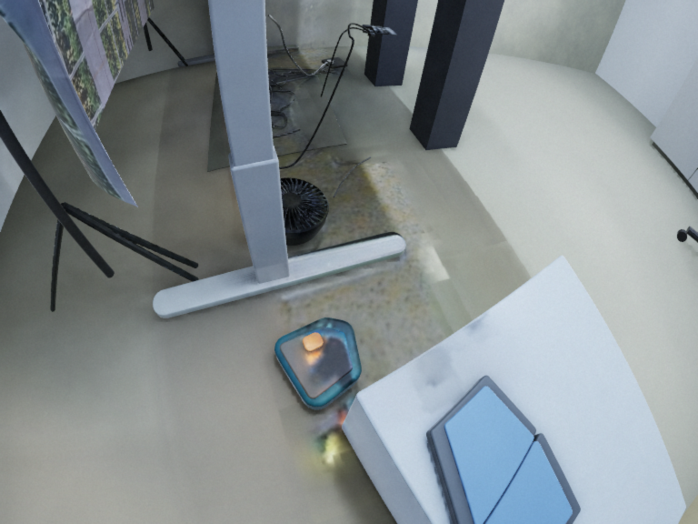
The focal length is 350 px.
### Say which is nearer to the lens: the surface at x=108, y=253 or the teal-rimmed container seen at x=331, y=349.
the teal-rimmed container seen at x=331, y=349

### how far the surface at x=108, y=253 from the teal-rimmed container seen at x=331, y=349
around 71.7 centimeters

### Farther one, the surface at x=313, y=370 or the surface at x=583, y=399?
the surface at x=313, y=370

### Could you estimate how far the surface at x=94, y=295 is from the camera?
around 78.3 centimeters

### Guess how far the surface at x=322, y=468 is from the lens.
around 62.3 centimeters

### Need depth of the surface at x=579, y=155 from the camera.
around 136.5 centimeters

